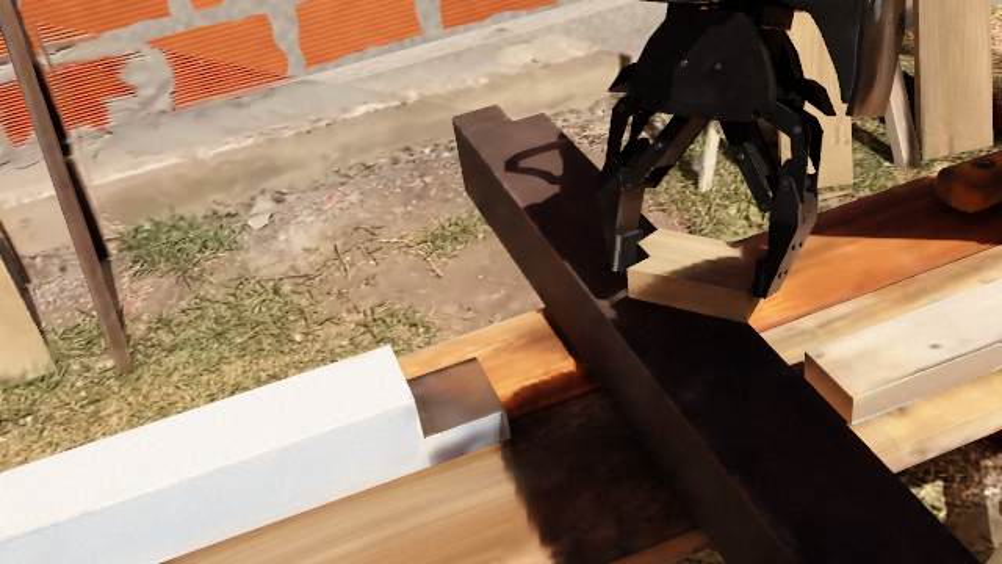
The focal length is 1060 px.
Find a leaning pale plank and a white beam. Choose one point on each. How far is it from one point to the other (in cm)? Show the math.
Leaning pale plank: at (958, 61), depth ≈ 204.7 cm
White beam: at (349, 436), depth ≈ 57.8 cm
Offset across the image ≈ 109.3 cm
Depth offset = 204.7 - 57.8 = 146.9 cm
Distance = √(offset across the image² + depth offset²) = √(109.3² + 146.9²) = 183.1 cm
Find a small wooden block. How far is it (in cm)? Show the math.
Location: (706, 284)
Edges: (637, 262), (752, 285)
Apparent span = √((752 - 637)² + (285 - 262)²) = 117 px
Actual span ≈ 6.1 cm
Distance = focal length · actual span / apparent span = 1060 · 6.1 / 117 = 55.3 cm
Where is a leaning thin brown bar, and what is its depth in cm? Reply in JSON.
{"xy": [66, 188], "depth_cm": 182.8}
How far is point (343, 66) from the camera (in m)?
2.203
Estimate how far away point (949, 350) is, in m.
0.596
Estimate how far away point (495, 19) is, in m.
2.264
